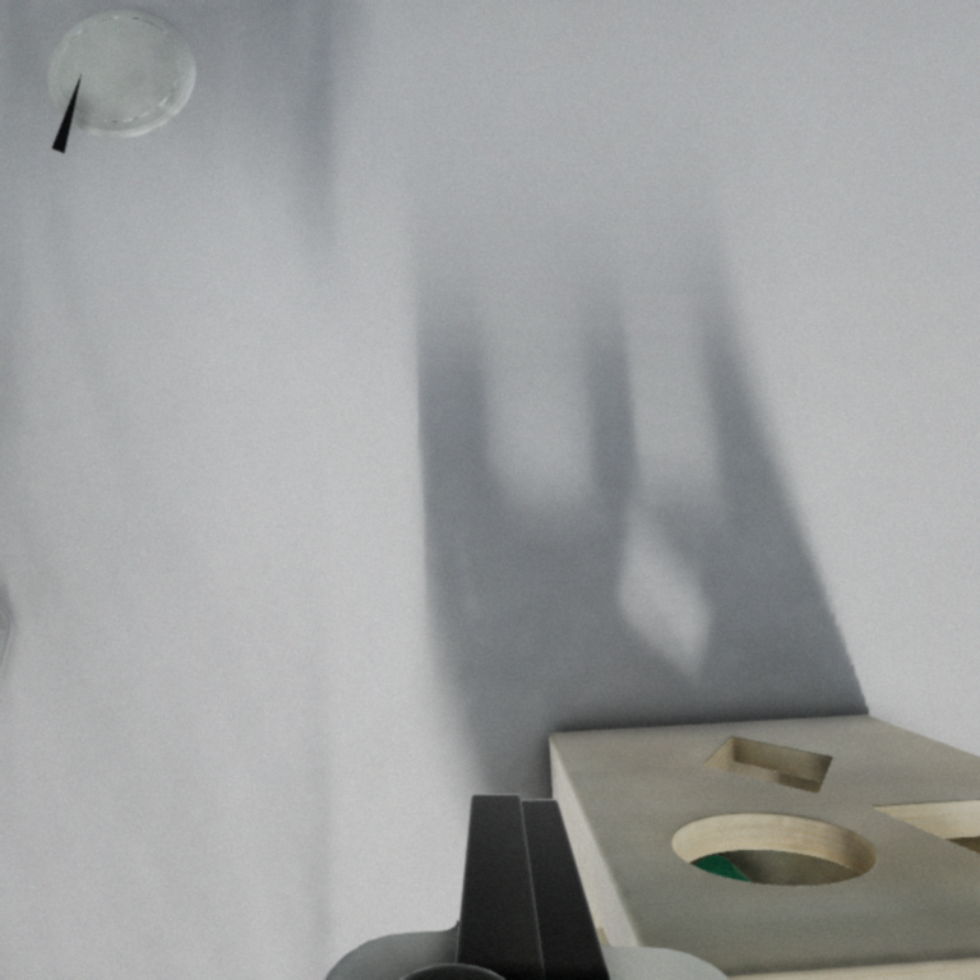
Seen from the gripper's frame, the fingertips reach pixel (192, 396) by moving 139 millimeters left, 118 millimeters up and 157 millimeters forward.
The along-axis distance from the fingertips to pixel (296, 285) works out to 159 millimeters.
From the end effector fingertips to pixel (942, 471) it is 276 millimeters.
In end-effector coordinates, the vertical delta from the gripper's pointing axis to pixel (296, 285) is 172 millimeters up.
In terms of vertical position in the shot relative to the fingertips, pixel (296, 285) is further up.
